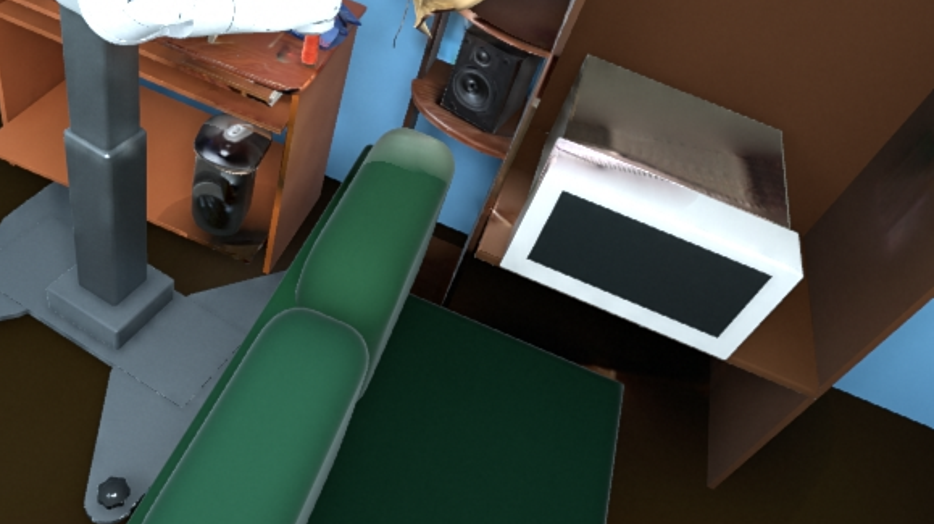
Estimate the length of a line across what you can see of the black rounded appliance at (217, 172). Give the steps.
Actual size ≈ 16.1 cm
Opposite edges: (195, 165), (254, 185)
Size in the image = √((254 - 195)² + (185 - 165)²) = 62 px
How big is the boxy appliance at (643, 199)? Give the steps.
Actual size ≈ 55.3 cm
Opposite edges: (540, 157), (801, 265)
Size in the image = √((801 - 540)² + (265 - 157)²) = 282 px
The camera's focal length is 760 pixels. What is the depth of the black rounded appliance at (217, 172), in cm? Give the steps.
Distance = focal length × actual size / size in the image = 760 × 16.1 / 62 = 197.4 cm
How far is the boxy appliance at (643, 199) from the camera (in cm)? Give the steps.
Distance = focal length × actual size / size in the image = 760 × 55.3 / 282 = 149.0 cm
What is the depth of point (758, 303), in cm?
155.4
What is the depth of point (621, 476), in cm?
200.5
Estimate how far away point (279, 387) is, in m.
1.047
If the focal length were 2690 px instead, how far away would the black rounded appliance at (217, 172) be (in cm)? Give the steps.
Distance = focal length × actual size / size in the image = 2690 × 16.1 / 62 = 698.5 cm
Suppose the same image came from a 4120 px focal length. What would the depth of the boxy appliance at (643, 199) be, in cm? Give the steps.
Distance = focal length × actual size / size in the image = 4120 × 55.3 / 282 = 807.9 cm
